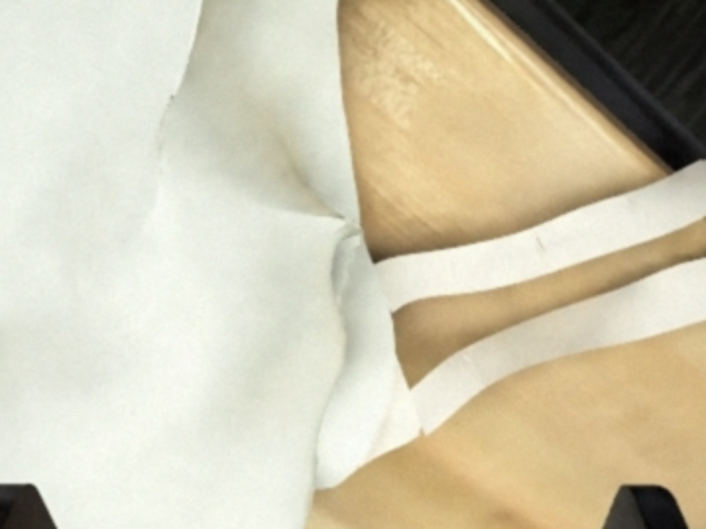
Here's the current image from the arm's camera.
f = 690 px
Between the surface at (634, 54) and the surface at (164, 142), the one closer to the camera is the surface at (164, 142).
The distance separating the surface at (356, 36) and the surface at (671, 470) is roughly 27.2 centimetres.
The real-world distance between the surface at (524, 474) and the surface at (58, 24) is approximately 30.5 centimetres.
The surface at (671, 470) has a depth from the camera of 35.6 centimetres.
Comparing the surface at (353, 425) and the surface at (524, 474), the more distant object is the surface at (524, 474).
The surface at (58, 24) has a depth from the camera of 23.0 centimetres.
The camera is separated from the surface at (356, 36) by 26.4 centimetres.
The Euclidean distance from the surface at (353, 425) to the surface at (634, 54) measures 111.8 centimetres.
